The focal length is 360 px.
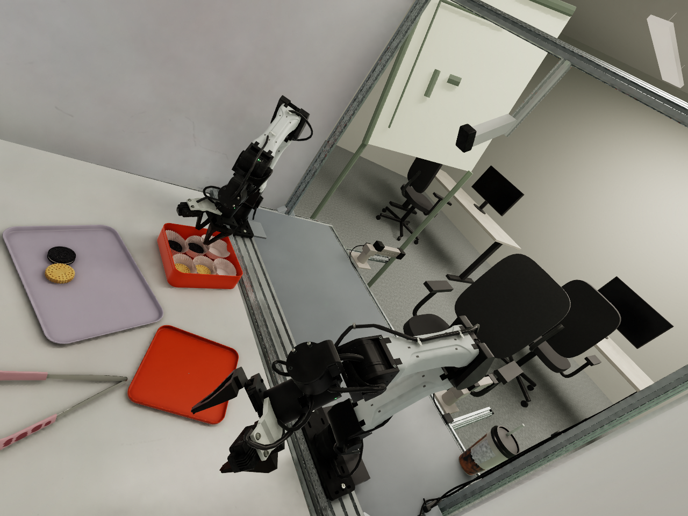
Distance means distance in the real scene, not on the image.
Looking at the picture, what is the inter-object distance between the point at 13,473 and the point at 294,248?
3.272ft

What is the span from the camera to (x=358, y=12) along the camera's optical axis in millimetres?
1115

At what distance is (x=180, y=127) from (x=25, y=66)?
37.2 cm

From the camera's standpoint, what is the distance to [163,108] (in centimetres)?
108.2

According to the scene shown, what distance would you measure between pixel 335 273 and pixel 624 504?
4.581 ft

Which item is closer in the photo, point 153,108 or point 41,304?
point 41,304

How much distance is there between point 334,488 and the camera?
2.458 feet

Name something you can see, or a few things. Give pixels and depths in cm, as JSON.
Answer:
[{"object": "purple tray", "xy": [108, 306], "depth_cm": 77.6}, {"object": "takeaway cup", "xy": [495, 450], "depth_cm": 99.9}]

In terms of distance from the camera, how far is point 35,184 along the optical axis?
897 mm

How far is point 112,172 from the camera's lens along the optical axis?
1.088 meters

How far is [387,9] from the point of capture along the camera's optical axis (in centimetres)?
114.6

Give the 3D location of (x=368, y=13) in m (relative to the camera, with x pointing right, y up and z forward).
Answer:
(0.076, 0.762, 1.131)

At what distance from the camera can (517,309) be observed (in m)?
2.082

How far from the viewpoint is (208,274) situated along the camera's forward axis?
94.0 centimetres

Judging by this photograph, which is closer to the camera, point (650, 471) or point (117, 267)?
point (650, 471)

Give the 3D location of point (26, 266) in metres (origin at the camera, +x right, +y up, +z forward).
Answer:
(-0.644, -0.017, 0.735)

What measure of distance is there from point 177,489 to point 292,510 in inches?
8.69

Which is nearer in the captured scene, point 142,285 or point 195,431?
point 195,431
